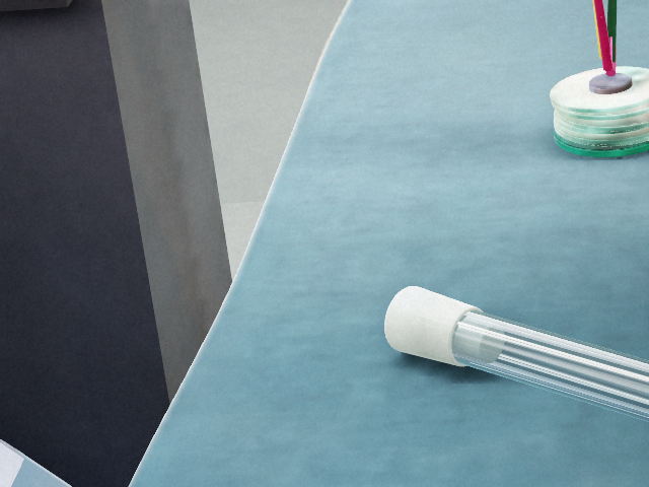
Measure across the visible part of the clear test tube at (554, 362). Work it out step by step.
True size ≈ 1.5 cm
Edge pixels: (546, 390), (563, 335)
Size in pixels = √((563 - 546)² + (390 - 335)²) = 58 px
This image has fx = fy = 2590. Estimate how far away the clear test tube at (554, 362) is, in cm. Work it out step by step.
Distance = focal length × true size / size in pixels = 2590 × 1.5 / 58 = 67.0 cm
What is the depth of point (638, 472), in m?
0.64
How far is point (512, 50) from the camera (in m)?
0.91
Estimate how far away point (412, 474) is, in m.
0.65
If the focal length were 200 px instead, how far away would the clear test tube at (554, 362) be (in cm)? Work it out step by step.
Distance = focal length × true size / size in pixels = 200 × 1.5 / 58 = 5.2 cm
